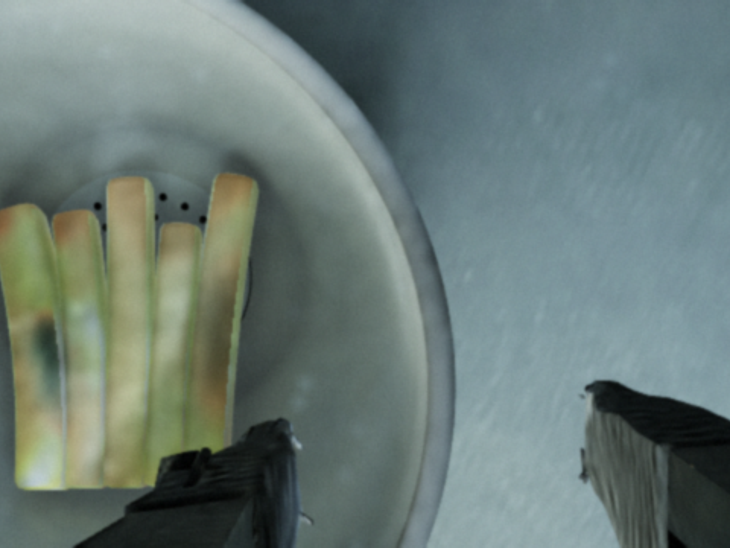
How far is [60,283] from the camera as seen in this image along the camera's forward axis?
0.241 meters

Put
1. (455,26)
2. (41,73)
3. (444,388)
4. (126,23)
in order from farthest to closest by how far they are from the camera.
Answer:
(455,26), (41,73), (126,23), (444,388)

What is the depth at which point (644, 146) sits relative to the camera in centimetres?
25.9

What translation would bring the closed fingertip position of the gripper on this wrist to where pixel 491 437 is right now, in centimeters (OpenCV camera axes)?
(2.0, 1.8, 11.9)

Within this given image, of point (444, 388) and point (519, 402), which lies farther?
point (519, 402)

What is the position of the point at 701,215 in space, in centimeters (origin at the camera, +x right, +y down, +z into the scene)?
(7.8, -1.4, 26.1)

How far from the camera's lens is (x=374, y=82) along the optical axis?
0.257m

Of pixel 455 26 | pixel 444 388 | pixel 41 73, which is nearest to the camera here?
pixel 444 388

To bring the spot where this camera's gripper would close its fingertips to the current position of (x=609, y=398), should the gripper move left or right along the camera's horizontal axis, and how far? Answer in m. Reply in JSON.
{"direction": "right", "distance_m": 0.020}

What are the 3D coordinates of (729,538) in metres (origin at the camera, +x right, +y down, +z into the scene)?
(0.034, 0.024, 0.105)

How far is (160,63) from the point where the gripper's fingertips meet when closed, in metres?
0.112

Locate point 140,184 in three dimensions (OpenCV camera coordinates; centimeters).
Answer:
(-4.8, -1.9, 24.6)

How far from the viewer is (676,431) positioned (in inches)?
4.84

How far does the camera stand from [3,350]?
25.9 cm

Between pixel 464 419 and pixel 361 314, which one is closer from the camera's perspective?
pixel 361 314

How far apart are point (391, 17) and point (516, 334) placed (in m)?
0.078

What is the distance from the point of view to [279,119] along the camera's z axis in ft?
0.749

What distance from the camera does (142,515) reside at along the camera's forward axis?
0.115m

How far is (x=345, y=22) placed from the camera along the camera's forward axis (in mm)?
255

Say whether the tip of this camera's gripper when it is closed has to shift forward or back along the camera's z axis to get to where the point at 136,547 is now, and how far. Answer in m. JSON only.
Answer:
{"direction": "back", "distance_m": 0.044}

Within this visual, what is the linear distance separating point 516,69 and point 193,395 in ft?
0.333

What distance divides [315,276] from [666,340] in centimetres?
8.4

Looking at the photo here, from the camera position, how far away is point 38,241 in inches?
9.50

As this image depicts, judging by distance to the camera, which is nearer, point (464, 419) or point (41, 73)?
point (41, 73)

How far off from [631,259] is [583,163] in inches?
0.99

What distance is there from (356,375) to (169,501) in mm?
115

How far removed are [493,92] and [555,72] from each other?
0.048ft
